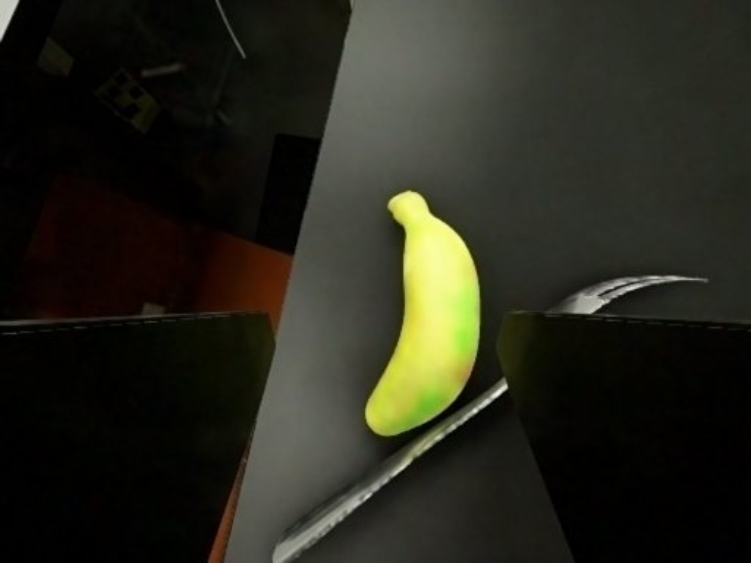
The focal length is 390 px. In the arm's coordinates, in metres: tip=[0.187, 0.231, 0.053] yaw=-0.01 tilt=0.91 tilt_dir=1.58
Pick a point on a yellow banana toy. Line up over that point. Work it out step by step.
Yellow banana toy: at (440, 368)
Where the gripper would land: (385, 345)
Gap right in the picture ≈ 0.019 m
Gap up in the picture ≈ -0.010 m
Picture right, in the arm's axes = (cos(yaw), sin(yaw)) = (cos(-0.01), sin(-0.01)) = (1.000, -0.010)
Picture up, in the arm's axes = (-sin(yaw), cos(yaw)) = (0.010, 1.000)
Move = gap right × picture right + gap up × picture up = 0.019 × (1.000, -0.010) + (-0.010) × (0.010, 1.000) = (0.019, -0.010) m
New position = tip + move = (0.187, 0.231) + (0.019, -0.010) = (0.206, 0.221) m
Distance to move = √(0.019² + (-0.010)²) = 0.021 m
Lined up already (within 0.02 m)? 0.021 ≥ 0.02, so no
